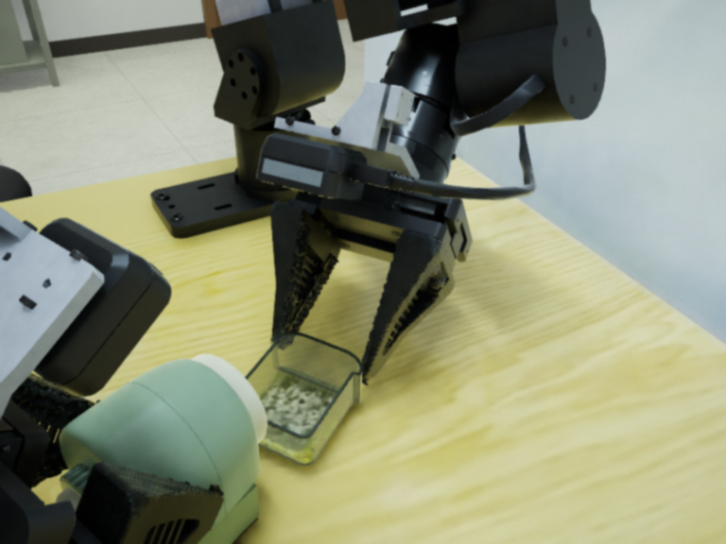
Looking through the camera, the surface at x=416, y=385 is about 36.2 centimetres away.
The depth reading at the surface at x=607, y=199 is 47.7 centimetres.
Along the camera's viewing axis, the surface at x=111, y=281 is 17.4 centimetres out.
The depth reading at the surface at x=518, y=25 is 31.9 centimetres.
